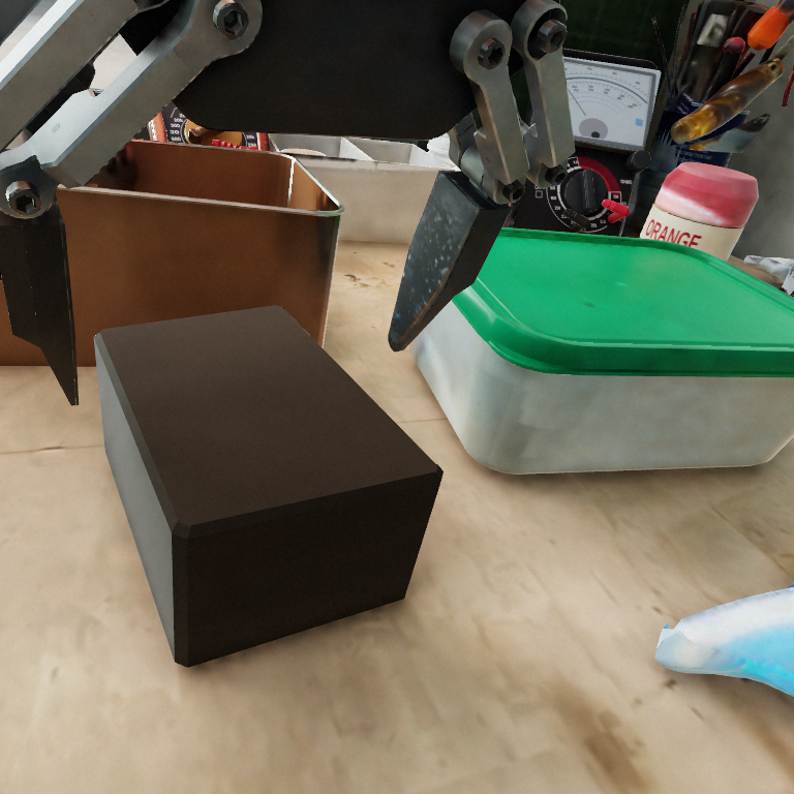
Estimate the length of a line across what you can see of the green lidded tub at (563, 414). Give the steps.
Physical size ≈ 16.6 cm
Opposite edges: (424, 376), (784, 445)
Apparent size = √((784 − 424)² + (445 − 376)²) = 367 px
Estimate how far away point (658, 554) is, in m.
0.226
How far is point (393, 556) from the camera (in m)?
0.173
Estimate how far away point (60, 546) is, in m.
0.192
